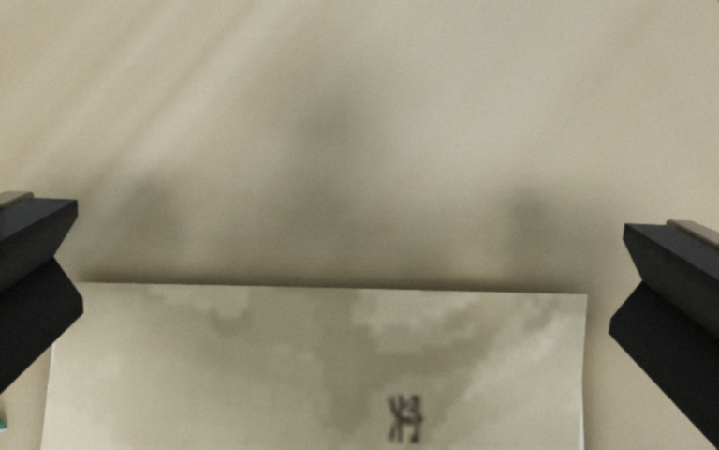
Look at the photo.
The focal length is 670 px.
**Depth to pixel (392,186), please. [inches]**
Around 7.6 in.

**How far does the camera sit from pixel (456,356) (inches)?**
Around 6.7 in.

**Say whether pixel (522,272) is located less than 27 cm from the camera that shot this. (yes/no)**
Yes.

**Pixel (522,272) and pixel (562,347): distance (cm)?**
Around 2.7 cm.

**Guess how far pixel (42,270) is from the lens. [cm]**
Around 10.8 cm.

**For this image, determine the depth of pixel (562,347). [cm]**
Around 17.0 cm.

